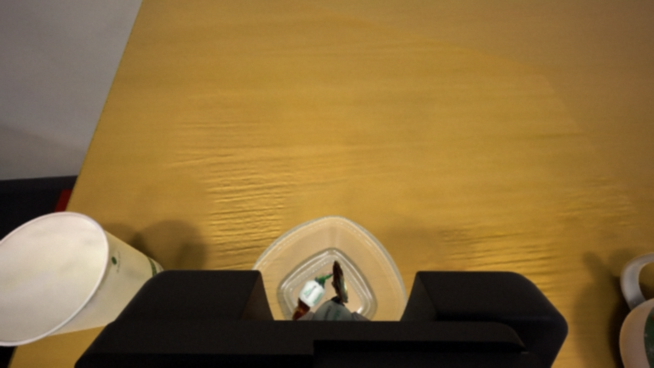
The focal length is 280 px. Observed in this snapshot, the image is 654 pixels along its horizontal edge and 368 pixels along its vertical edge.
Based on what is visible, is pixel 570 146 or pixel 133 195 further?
pixel 570 146

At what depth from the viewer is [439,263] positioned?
303 millimetres

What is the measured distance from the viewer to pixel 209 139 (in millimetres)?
375

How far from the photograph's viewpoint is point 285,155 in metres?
0.363

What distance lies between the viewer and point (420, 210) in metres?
0.329

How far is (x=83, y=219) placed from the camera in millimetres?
219

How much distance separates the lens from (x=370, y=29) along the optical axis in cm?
46.9

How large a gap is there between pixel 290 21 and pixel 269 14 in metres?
0.043

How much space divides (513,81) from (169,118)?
1.624ft

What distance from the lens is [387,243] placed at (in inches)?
12.31

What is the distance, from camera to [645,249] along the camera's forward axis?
12.11 inches

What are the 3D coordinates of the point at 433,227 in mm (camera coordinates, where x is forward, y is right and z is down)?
(320, 120, 49)

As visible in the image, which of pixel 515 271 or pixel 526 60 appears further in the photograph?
pixel 526 60

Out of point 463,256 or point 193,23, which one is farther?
point 193,23

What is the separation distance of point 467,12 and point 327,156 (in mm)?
374

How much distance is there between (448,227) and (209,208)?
0.276m

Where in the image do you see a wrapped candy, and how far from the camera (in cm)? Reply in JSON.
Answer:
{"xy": [335, 306], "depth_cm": 14.6}

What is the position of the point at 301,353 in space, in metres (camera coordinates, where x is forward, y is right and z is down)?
(0.036, -0.003, 0.021)
